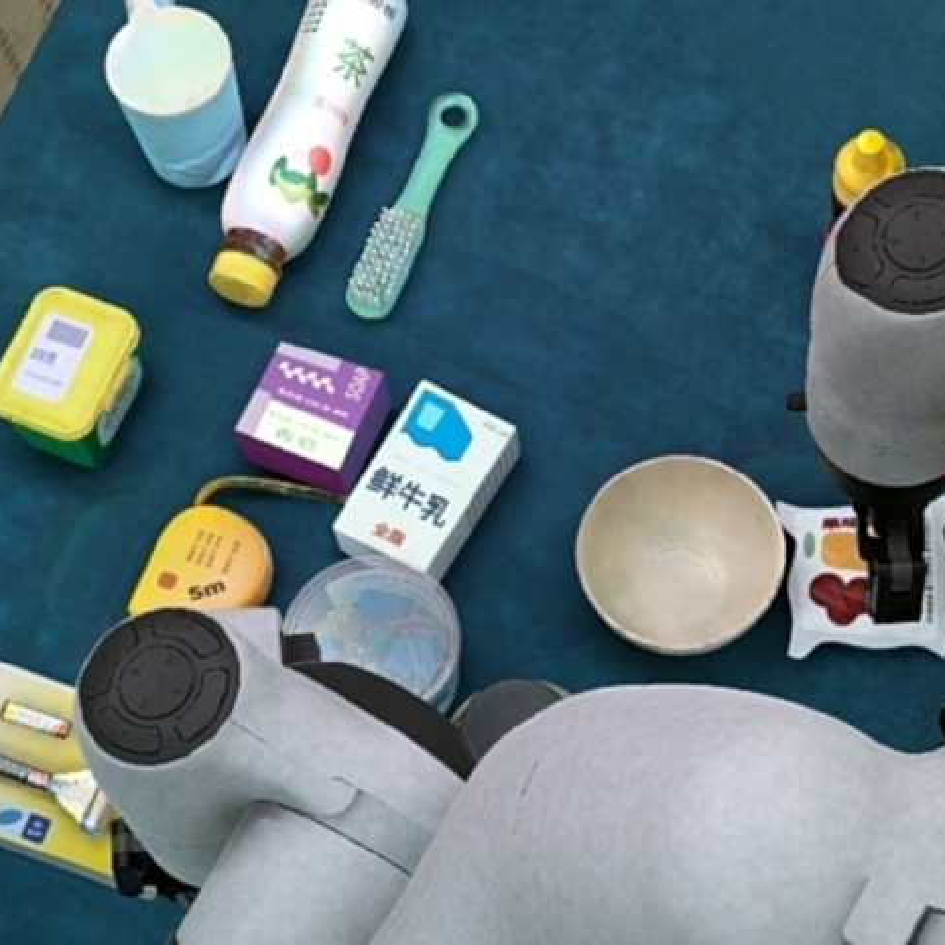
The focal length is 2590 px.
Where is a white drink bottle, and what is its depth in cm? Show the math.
Pixel: (288, 191)
Endpoints: (266, 108), (349, 143)
Span in pixels = √((349 - 266)² + (143 - 108)²) = 90 px
True span ≈ 5.6 cm
Distance = focal length × true span / span in pixels = 2590 × 5.6 / 90 = 161.2 cm
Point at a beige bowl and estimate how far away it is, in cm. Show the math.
Pixel: (711, 577)
Endpoints: (577, 554), (785, 554)
Span in pixels = 785 - 577 = 208 px
True span ≈ 11.8 cm
Distance = focal length × true span / span in pixels = 2590 × 11.8 / 208 = 146.9 cm
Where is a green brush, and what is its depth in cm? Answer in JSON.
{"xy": [394, 256], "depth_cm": 160.7}
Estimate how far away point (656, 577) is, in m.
1.514
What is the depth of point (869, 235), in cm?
111.3
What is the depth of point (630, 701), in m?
0.838
